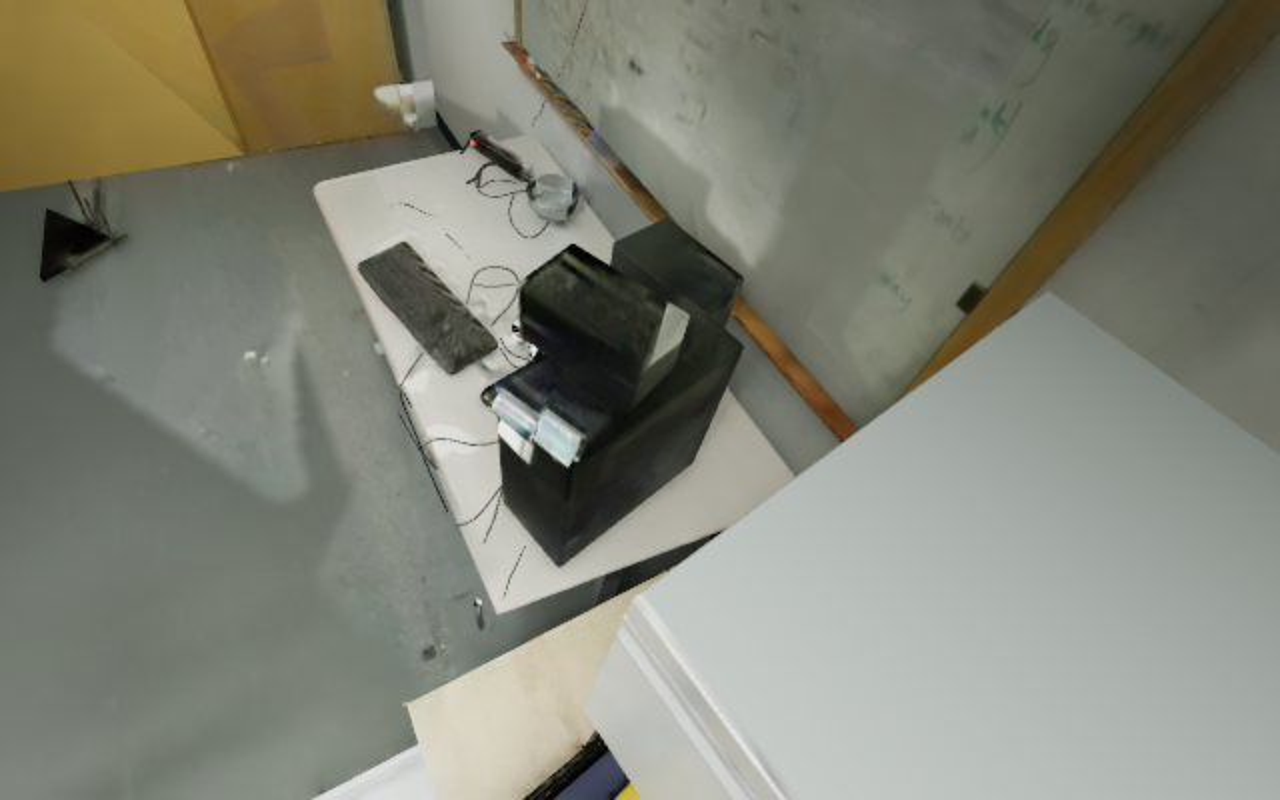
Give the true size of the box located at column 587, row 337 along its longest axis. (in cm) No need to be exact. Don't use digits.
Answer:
Twenty-six centimetres.
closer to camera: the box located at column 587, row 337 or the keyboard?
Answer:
The box.
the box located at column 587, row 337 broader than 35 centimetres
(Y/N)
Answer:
N.
